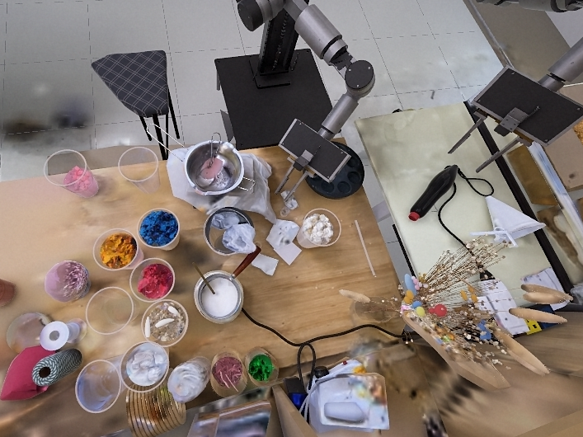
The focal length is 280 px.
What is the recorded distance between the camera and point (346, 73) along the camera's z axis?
59.0cm

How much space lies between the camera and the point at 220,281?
61.5 cm

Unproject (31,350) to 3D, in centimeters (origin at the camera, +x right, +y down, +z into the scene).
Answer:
(-56.8, 28.8, 53.1)

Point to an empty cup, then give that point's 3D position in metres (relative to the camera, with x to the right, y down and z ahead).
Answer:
[118,307], at (-0.426, 0.215, 0.628)

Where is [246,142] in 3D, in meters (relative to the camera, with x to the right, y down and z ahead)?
(-0.214, -0.340, 1.230)

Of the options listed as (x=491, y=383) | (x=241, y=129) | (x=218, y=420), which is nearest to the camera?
(x=491, y=383)

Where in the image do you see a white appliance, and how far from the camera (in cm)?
[367, 406], 61.4 cm

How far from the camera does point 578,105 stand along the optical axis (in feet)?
1.966

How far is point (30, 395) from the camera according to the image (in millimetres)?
522

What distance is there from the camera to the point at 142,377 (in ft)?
1.715

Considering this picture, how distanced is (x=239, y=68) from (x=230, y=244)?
1115mm

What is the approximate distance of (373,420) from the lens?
0.610 m

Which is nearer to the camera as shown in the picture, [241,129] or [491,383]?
[491,383]

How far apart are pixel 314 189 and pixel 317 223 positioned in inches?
6.30

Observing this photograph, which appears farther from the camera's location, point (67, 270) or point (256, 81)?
point (256, 81)

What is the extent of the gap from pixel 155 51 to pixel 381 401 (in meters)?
1.287

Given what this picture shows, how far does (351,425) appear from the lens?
597 millimetres

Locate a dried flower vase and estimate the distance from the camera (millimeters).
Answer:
(488,378), 458 millimeters

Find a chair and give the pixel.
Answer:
(129, 71)

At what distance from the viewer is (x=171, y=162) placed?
666 mm

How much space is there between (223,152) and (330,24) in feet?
1.153
